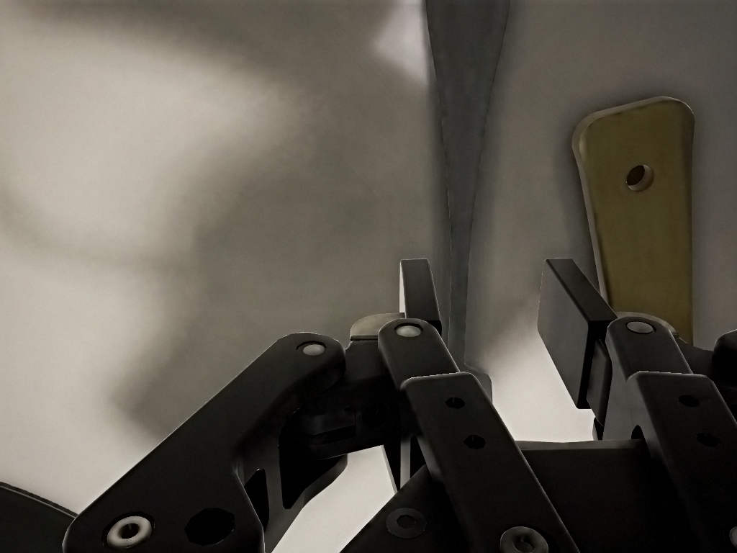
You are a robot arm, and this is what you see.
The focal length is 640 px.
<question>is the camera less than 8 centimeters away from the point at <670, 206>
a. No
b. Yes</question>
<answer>a.</answer>
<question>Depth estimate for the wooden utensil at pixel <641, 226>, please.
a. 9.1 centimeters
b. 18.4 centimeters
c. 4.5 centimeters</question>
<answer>b.</answer>
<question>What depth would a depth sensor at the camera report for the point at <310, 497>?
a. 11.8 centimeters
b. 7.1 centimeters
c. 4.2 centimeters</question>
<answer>a.</answer>
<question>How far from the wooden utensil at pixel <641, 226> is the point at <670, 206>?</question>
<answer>0.9 centimeters</answer>
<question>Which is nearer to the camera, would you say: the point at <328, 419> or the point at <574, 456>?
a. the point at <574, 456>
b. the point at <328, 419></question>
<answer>a.</answer>
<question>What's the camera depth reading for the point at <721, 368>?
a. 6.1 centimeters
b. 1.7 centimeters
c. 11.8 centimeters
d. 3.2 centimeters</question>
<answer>c.</answer>
